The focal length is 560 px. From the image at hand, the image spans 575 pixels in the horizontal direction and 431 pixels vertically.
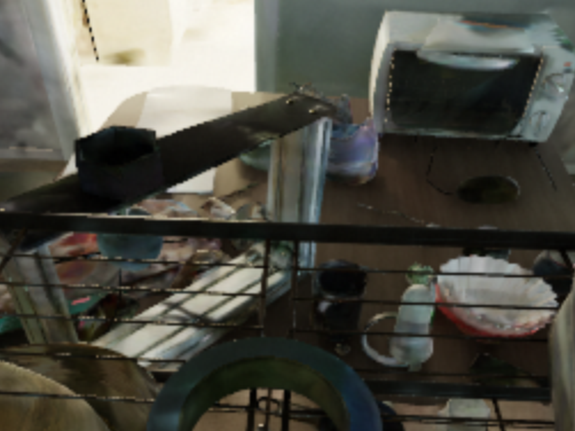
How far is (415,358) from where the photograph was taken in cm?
66.8

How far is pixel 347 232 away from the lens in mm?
404

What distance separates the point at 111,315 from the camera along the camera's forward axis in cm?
69.9

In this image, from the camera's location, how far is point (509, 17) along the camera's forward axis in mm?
1259

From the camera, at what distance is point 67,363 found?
495 mm

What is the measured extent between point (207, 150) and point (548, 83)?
77.9 centimetres

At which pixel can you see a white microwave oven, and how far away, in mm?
(534,85), 1137 mm

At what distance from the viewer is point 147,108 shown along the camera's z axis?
1.327 metres

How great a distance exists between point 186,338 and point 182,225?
0.324 meters

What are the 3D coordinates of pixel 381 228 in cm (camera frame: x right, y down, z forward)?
(6.7, 1.2, 40.6)

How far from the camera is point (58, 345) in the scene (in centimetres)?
49.3

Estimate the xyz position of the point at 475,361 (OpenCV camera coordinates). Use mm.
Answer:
(235, 187, 689)

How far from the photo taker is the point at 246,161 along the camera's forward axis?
113.0cm
